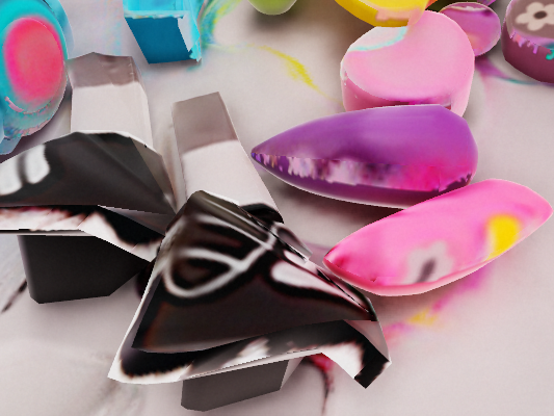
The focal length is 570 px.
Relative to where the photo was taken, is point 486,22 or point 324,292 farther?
point 486,22

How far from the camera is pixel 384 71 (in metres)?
0.16

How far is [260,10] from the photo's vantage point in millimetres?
201

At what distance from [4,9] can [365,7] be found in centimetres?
10.3

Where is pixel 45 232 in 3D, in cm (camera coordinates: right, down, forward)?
(-5.2, 0.5, 12.7)

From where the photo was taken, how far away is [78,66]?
0.19m

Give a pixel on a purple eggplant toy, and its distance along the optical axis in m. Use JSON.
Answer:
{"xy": [410, 167], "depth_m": 0.137}

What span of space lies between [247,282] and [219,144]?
53 millimetres

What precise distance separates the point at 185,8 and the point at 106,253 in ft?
0.30

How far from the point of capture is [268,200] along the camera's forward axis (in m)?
0.14

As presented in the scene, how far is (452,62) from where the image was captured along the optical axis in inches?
6.09

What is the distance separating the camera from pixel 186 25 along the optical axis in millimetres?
183

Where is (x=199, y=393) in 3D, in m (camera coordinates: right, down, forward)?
(-0.018, 0.044, 0.134)

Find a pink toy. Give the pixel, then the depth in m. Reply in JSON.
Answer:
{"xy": [383, 267], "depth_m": 0.125}

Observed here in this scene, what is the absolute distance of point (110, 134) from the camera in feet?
0.50

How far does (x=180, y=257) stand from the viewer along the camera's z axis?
0.390ft

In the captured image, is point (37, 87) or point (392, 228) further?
point (37, 87)

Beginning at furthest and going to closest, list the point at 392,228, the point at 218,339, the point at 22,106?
1. the point at 22,106
2. the point at 392,228
3. the point at 218,339

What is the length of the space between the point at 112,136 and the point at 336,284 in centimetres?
7.3

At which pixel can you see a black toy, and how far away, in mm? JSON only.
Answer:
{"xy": [71, 226], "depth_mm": 127}
